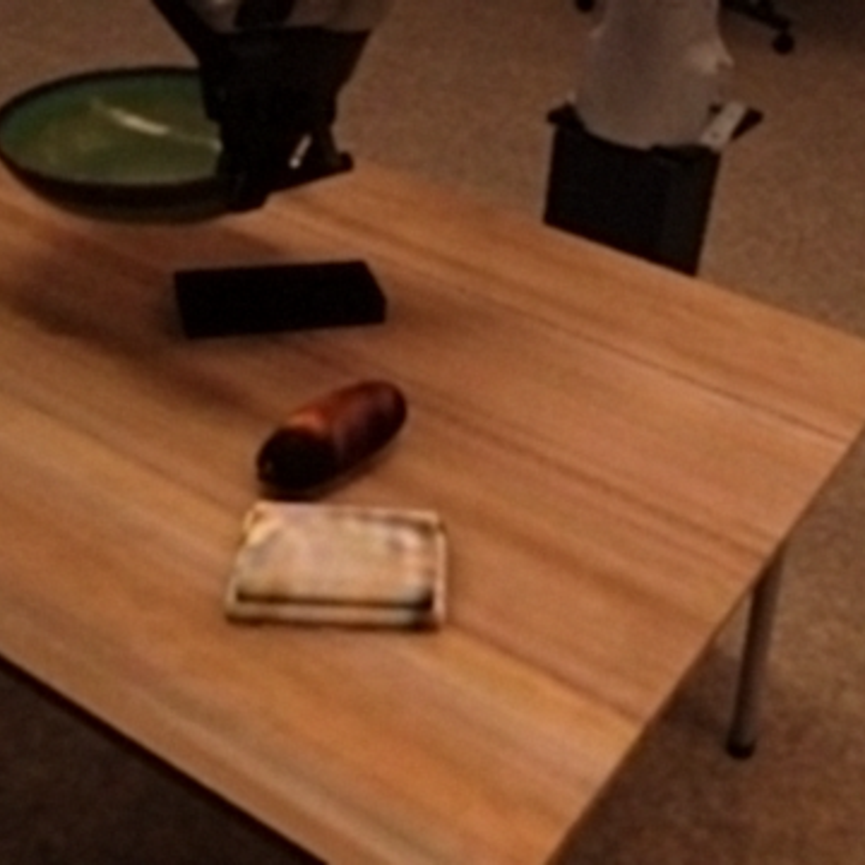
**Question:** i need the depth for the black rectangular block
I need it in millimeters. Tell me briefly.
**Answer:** Somewhere near 831 millimeters.

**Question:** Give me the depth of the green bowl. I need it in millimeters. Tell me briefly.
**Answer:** Approximately 830 millimeters.

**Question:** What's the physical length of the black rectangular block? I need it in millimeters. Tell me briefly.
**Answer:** Roughly 138 millimeters at its longest.

